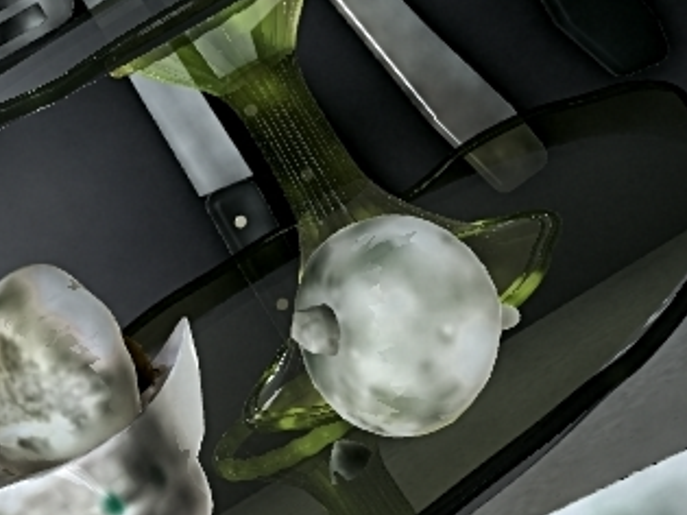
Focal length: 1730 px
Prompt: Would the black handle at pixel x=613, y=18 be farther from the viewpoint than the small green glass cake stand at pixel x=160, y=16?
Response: yes

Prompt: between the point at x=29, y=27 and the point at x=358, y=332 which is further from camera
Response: point at x=29, y=27

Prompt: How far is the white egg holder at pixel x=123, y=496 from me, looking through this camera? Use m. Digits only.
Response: 0.413

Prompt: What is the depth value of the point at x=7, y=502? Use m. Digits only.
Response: 0.413

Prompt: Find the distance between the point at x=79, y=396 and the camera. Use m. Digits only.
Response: 0.405

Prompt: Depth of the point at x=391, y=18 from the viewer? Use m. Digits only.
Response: 0.731

